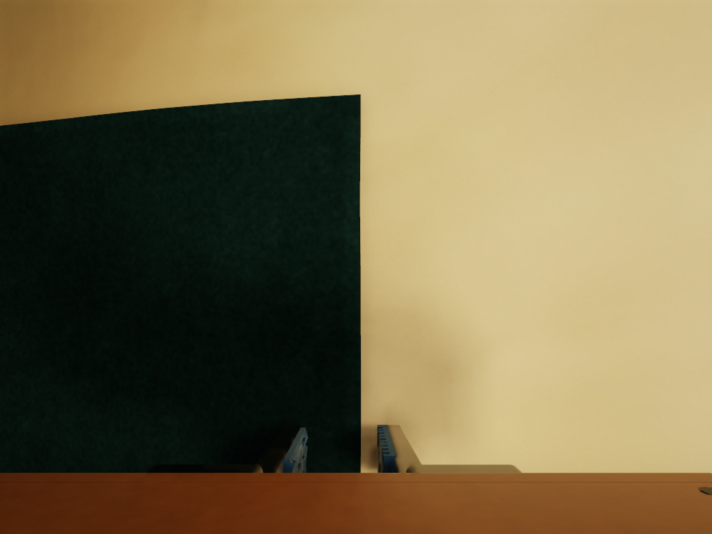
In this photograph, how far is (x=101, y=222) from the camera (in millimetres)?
210

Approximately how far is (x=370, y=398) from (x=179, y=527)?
121mm

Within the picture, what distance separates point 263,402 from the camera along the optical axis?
0.19m

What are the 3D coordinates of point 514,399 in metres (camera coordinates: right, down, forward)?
(0.061, 0.051, 0.163)

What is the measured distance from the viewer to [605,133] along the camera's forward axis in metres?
0.16

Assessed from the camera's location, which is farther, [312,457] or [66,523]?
[312,457]

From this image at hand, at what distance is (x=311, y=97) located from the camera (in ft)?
0.60

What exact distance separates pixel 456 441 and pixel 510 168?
0.359 ft

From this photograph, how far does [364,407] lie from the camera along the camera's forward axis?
0.18m

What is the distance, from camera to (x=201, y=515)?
6.6 cm

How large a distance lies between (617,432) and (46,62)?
31.5 centimetres

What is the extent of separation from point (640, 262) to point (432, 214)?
0.08 meters

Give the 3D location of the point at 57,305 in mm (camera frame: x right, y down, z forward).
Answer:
(-153, 20, 217)

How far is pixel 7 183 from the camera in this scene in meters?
0.23

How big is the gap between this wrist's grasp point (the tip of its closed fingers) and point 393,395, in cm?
3.1

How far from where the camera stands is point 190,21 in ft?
0.66

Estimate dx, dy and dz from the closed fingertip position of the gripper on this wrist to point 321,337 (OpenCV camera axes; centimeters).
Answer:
(-1.0, -4.4, 1.5)

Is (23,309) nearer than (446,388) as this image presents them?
No

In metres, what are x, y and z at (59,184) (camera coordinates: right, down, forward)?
(-0.152, -0.042, 0.216)

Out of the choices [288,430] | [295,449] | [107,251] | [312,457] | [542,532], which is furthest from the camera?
[107,251]

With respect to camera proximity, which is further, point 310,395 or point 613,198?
point 310,395

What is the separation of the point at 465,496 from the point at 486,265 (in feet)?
0.35

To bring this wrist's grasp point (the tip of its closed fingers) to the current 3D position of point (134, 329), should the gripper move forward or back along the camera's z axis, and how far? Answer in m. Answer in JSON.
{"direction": "forward", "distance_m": 0.039}

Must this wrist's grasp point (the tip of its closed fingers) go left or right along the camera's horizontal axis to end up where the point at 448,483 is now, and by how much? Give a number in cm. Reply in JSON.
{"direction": "right", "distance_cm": 2.2}

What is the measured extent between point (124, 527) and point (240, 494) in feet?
0.06

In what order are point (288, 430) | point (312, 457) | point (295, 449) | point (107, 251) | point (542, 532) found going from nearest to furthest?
1. point (542, 532)
2. point (295, 449)
3. point (288, 430)
4. point (312, 457)
5. point (107, 251)

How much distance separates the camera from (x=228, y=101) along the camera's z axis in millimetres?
195
